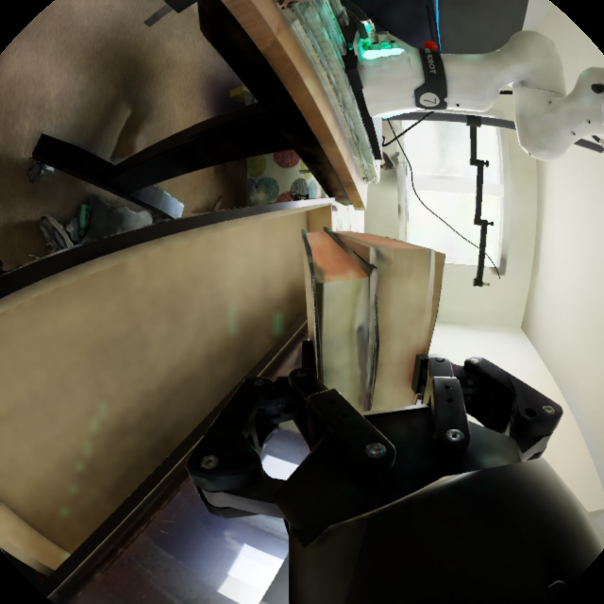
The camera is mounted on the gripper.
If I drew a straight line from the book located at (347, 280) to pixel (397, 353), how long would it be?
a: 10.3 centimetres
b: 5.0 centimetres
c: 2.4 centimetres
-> b
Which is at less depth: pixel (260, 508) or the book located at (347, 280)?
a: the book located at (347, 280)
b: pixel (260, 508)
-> b
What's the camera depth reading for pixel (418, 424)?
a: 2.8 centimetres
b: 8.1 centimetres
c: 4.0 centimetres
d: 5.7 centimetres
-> b
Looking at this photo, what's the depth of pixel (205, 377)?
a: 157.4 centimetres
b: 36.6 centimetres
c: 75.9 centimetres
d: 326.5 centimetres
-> b
